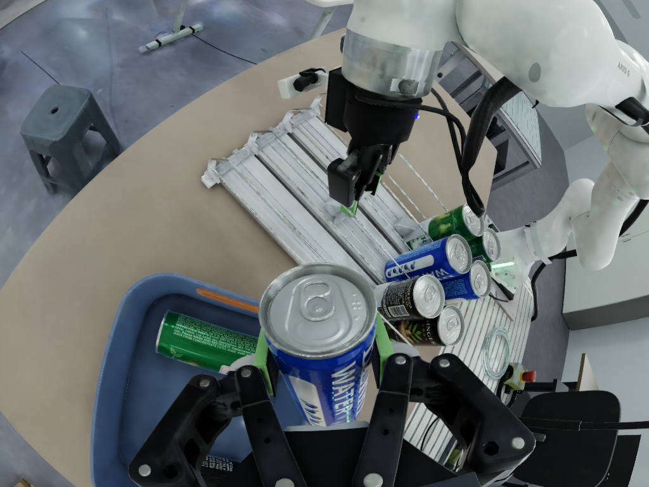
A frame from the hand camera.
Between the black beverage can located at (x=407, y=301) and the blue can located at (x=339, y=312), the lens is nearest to the blue can.
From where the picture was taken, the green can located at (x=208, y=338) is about 266 mm away.
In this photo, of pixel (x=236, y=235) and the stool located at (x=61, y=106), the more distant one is the stool located at (x=61, y=106).
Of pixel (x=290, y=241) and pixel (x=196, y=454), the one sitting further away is pixel (x=290, y=241).
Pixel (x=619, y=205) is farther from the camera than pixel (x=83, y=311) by 114 mm.
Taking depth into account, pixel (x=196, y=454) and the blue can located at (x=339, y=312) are 89 mm apart.
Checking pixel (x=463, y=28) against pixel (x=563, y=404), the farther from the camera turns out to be pixel (x=563, y=404).
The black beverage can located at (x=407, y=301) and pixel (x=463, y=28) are 280 mm apart.
